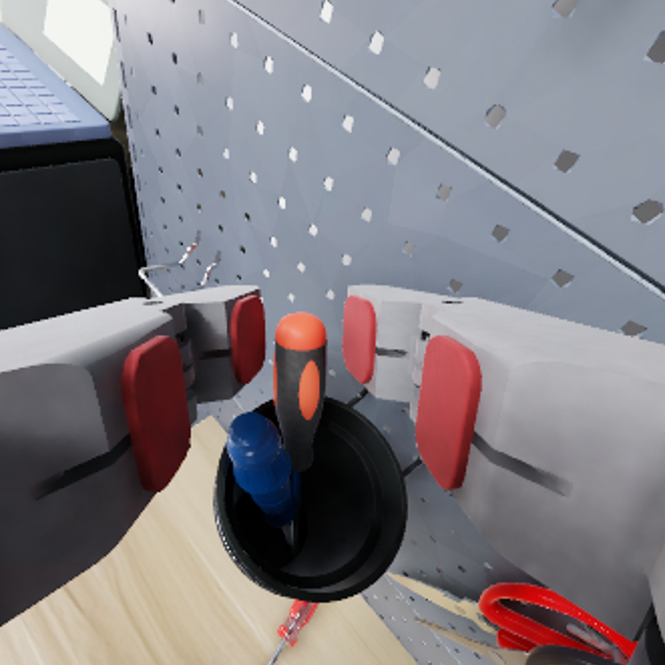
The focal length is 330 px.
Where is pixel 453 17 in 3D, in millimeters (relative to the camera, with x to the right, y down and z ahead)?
(33, -90, 111)

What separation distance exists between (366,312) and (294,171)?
9.7cm

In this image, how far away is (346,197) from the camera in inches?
6.25

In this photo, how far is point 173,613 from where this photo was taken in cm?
28.4

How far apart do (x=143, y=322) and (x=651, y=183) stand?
130mm

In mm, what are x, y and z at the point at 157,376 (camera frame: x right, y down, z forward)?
(-36, 10, 62)

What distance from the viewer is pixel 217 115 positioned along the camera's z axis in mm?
191

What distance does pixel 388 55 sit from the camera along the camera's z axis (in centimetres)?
12.6

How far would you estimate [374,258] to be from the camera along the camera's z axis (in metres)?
0.162

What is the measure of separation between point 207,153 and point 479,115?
16.1 centimetres

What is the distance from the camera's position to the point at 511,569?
0.185 m

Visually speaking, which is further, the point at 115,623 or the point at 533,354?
the point at 115,623

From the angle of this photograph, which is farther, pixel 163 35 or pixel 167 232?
pixel 167 232

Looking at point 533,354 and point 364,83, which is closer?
point 533,354

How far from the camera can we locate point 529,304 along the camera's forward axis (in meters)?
0.127

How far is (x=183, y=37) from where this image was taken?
0.605 ft

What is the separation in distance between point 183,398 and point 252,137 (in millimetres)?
157
